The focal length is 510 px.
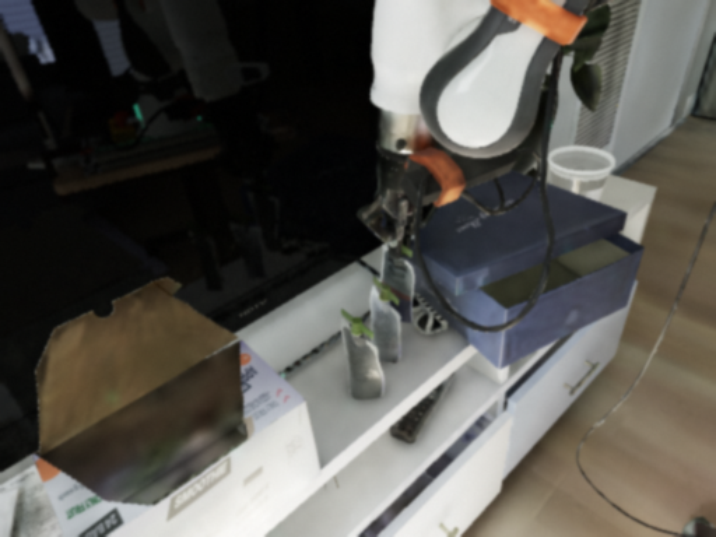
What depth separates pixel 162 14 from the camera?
56.6 cm

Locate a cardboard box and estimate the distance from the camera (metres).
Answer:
[143, 392], 0.562 metres

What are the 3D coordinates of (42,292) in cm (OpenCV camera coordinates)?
(-35.8, 2.8, 57.9)

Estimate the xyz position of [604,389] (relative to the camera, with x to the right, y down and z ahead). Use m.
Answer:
(0.701, 0.344, 1.452)

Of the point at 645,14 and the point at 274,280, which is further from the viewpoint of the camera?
the point at 645,14

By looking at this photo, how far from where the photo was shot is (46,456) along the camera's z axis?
524mm

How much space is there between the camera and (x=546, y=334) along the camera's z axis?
2.467 ft

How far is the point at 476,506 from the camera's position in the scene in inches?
40.53

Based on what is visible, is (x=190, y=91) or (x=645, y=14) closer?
(x=190, y=91)

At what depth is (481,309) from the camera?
0.72 m

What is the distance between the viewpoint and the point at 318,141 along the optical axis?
0.78 metres

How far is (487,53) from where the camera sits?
395 mm

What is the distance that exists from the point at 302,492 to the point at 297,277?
1.122 ft

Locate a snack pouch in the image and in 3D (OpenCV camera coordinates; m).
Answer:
(389,344), at (0.046, 0.112, 0.748)

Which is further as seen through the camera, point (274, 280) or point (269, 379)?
point (274, 280)

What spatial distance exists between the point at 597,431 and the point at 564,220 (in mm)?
811

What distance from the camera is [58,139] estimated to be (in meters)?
0.54

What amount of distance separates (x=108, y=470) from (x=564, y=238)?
26.11 inches

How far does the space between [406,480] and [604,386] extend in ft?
2.96
